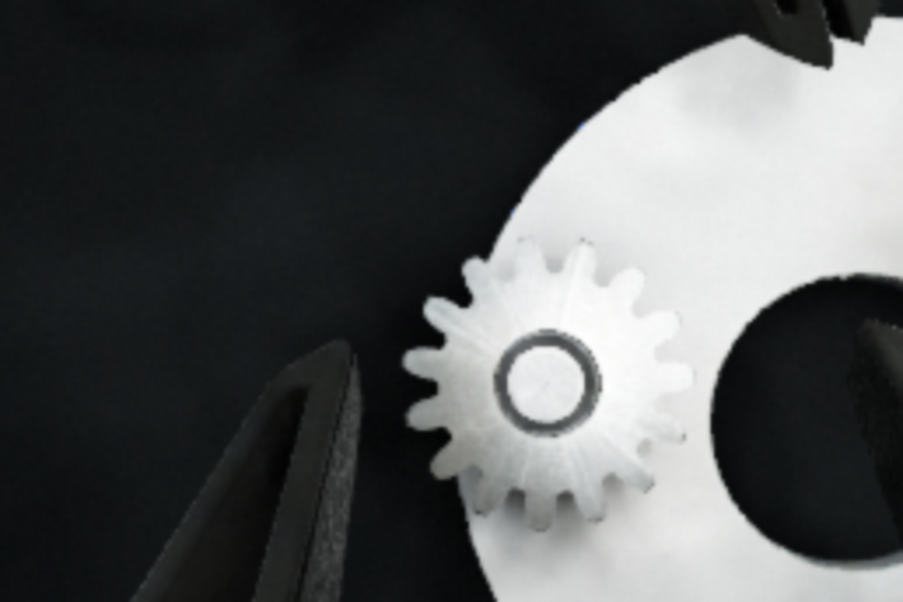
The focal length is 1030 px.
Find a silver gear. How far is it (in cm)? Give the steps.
Location: (533, 313)
Edge pixels: (549, 273), (549, 528)
Apparent size = 528 - 273 = 255 px
True size: about 3.7 cm
Distance = focal length * true size / apparent size = 1030 * 3.7 / 255 = 14.9 cm
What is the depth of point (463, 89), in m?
0.18
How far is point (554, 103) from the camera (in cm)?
18.1
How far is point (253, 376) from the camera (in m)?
0.18
